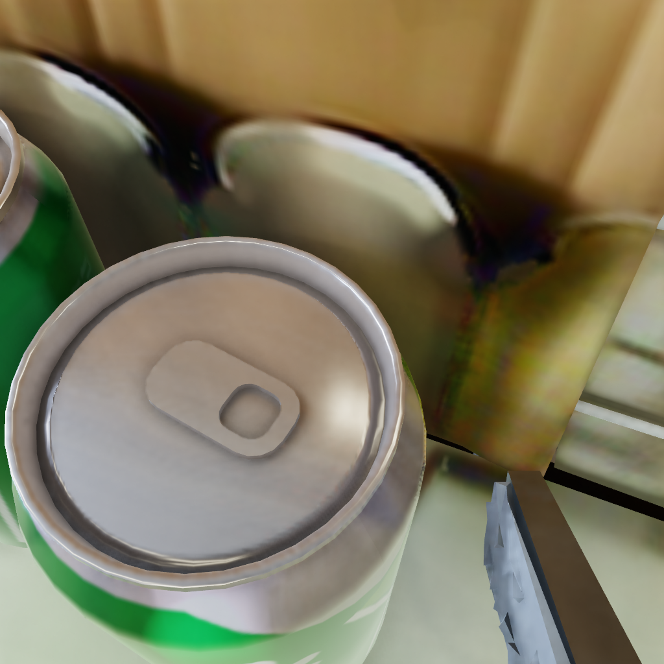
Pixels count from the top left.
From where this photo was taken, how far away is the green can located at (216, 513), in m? That's 0.085 metres.
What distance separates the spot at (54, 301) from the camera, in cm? 12.5 centimetres.
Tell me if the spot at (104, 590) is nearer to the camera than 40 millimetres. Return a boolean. false
